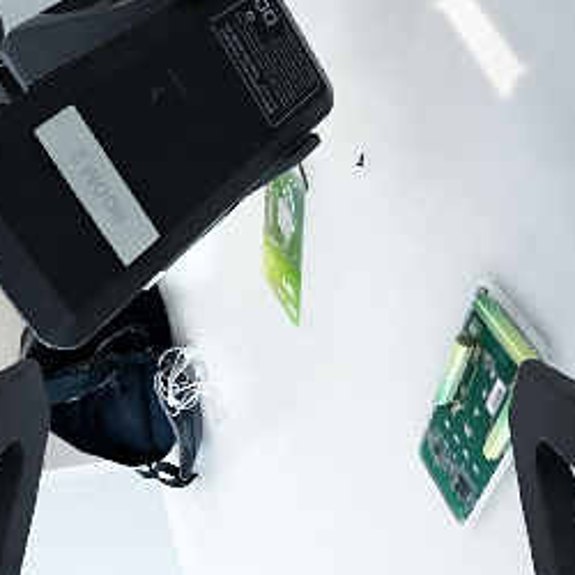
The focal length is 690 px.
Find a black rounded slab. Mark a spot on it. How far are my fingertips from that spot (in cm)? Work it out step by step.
Where the fingertips would meet: pixel (279, 393), depth ≈ 11.5 cm
Black rounded slab: pixel (17, 187), depth ≈ 15.4 cm
Forward = object depth − fingertip depth = 15.4 − 11.5 = 3.9 cm
Right of the fingertips ≈ -5.9 cm
Down from the fingertips ≈ -3.6 cm
Total distance = √(forward² + right² + down²) = √(3.9² + (-5.9)² + (-3.6)²) = 7.9 cm
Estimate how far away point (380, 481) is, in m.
0.40
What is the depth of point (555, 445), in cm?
9.2
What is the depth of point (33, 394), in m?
0.11
